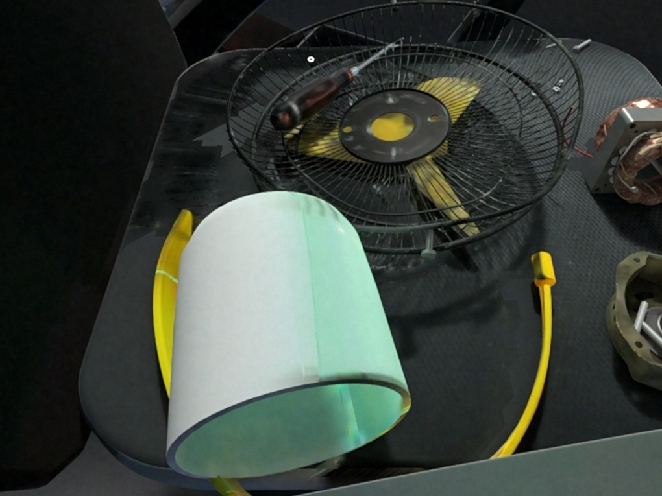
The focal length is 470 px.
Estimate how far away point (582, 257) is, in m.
0.366
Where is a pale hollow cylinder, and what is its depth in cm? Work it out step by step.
Pixel: (243, 410)
Opposite edges: (220, 207), (300, 468)
Span in the image = √((300 - 220)² + (468 - 207)²) = 273 px
Real span ≈ 15.2 cm
Depth = focal length × real span / span in the image = 470 × 15.2 / 273 = 26.2 cm
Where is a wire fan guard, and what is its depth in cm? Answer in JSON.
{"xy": [497, 229], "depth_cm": 33.4}
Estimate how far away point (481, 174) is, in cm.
41.2
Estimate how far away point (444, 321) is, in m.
0.325
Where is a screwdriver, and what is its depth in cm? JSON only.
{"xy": [304, 111], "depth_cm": 40.6}
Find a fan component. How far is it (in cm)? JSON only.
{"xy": [368, 144], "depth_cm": 40.9}
